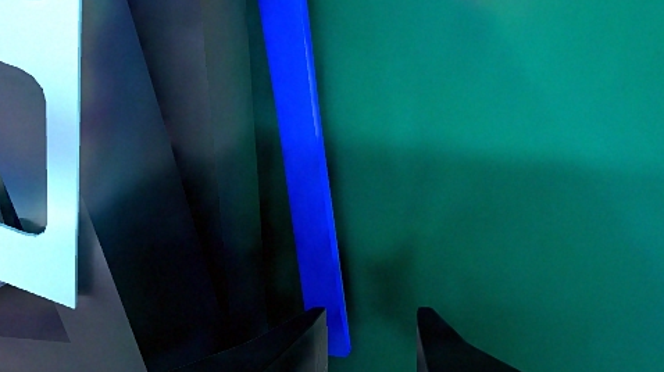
If I wanted my jaws lined up with point x=397, y=343, how far would I slide sideways? Reply in plain English.
Answer: About 4 millimetres to the right.
Determine the displacement, expressed in the gripper frame, that brings the fingertips to point x=350, y=128. Reply in plain English.
Answer: Roughly 5 millimetres to the left, 40 millimetres up and 11 millimetres forward.
Measure how far point x=397, y=343 sits above or below the gripper's centerline in the wrist view. Reply in plain English.
Answer: A correction of 14 millimetres down.
distance left right from fingers to point x=416, y=168? Reply in plain English.
Answer: Estimate: 9 millimetres to the right.
